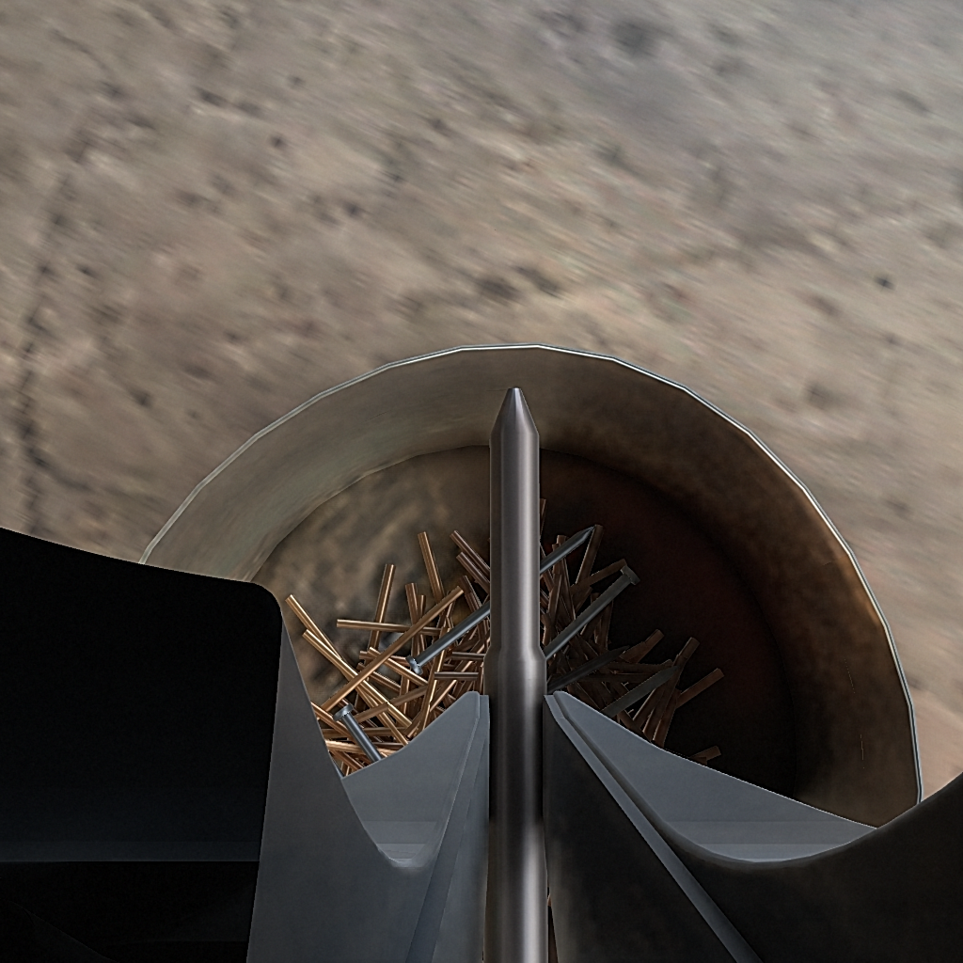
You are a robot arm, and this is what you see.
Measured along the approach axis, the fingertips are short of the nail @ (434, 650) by 0.042 m.
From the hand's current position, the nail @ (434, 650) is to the left.
